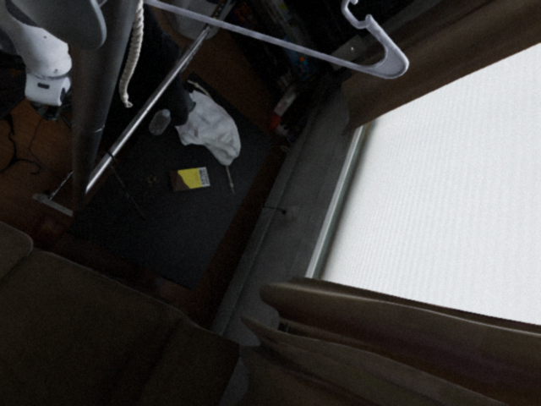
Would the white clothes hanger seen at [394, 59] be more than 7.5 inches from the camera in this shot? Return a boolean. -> True
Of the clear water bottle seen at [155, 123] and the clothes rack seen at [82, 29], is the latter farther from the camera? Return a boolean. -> False
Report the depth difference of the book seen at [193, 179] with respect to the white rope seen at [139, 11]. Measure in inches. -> Approximately 37.6 inches.
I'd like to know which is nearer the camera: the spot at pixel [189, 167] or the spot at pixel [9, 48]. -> The nearer one is the spot at pixel [9, 48].
